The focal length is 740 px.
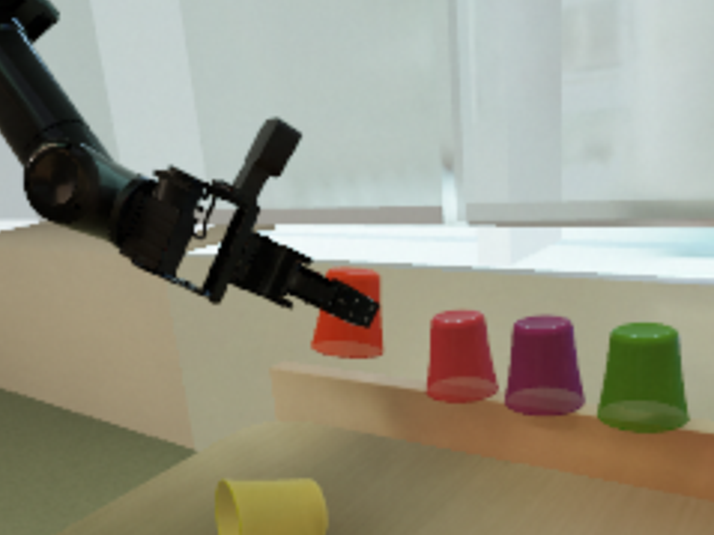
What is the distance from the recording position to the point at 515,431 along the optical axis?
0.762 m

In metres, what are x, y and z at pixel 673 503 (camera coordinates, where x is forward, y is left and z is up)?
(0.659, -0.274, -0.212)

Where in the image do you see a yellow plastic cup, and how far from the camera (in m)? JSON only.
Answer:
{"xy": [267, 527], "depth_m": 0.581}

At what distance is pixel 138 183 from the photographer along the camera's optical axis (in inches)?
26.33

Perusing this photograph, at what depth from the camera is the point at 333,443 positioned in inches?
32.77

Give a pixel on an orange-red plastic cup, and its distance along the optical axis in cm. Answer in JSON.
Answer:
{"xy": [330, 339], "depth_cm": 74.6}

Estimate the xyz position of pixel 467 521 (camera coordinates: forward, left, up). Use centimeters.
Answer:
(65.1, -9.6, -23.0)

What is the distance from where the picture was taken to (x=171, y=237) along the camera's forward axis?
0.661 meters

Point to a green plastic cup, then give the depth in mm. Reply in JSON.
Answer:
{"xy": [643, 393], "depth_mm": 664}

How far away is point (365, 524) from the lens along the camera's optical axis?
65.7 centimetres

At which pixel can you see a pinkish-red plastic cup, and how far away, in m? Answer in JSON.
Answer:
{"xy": [467, 345], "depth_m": 0.766}

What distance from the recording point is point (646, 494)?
67.7cm

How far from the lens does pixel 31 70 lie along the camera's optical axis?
0.703 m

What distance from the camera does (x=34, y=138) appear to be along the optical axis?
67.8cm

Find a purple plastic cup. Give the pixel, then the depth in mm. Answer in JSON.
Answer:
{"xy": [545, 390], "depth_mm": 717}
